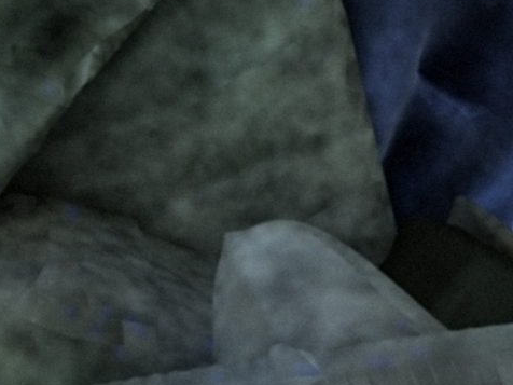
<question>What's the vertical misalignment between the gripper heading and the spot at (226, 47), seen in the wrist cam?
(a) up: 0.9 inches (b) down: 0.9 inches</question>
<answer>a</answer>
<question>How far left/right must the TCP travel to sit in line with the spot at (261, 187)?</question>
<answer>right: 0.2 inches</answer>
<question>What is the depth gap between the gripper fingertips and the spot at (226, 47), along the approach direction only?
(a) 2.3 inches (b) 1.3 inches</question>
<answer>a</answer>
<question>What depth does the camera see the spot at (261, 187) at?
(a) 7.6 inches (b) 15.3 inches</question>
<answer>a</answer>
